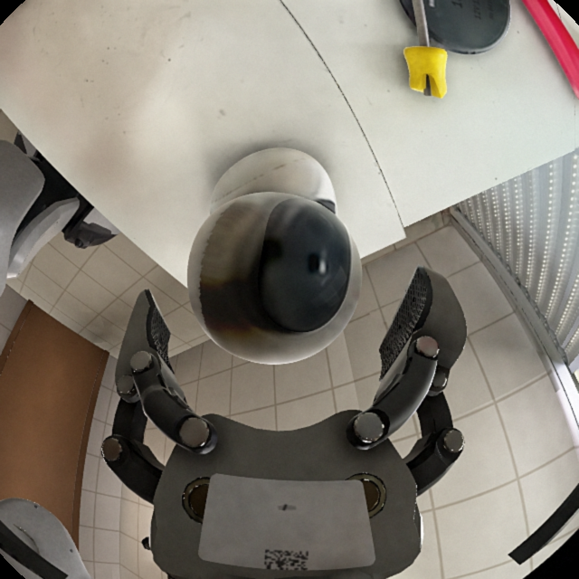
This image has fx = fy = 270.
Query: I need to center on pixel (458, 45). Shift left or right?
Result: right
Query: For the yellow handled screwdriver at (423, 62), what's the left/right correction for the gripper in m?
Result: 0.077 m right
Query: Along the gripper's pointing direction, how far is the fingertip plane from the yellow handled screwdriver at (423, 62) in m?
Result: 0.051 m
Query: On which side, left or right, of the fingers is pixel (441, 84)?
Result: right
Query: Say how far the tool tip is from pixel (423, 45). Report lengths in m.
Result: 0.151 m
